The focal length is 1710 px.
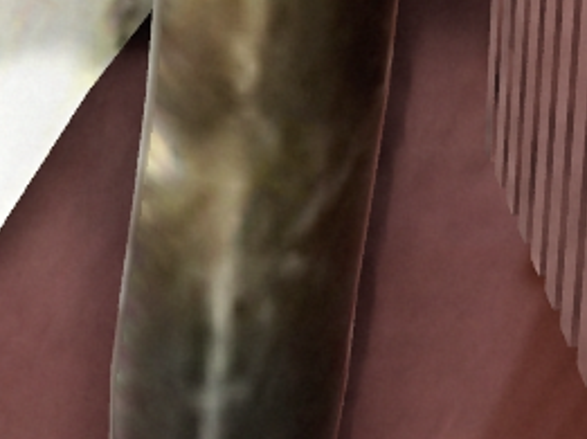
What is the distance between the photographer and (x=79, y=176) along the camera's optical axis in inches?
5.14

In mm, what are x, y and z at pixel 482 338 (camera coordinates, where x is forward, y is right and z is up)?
(138, 15, -9)

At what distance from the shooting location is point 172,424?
122 millimetres

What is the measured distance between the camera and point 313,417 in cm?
12.5

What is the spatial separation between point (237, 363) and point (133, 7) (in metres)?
0.026

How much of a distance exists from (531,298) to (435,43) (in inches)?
0.90

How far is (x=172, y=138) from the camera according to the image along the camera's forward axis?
11.4cm

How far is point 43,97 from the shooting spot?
0.124m

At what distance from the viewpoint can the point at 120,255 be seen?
0.133 meters

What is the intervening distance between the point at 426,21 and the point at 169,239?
27mm

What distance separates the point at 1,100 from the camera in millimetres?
124

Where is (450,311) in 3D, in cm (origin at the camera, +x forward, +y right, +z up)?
(13.7, 1.2, -0.7)

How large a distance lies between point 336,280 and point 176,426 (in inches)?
0.61

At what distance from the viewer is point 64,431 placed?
14.0 centimetres
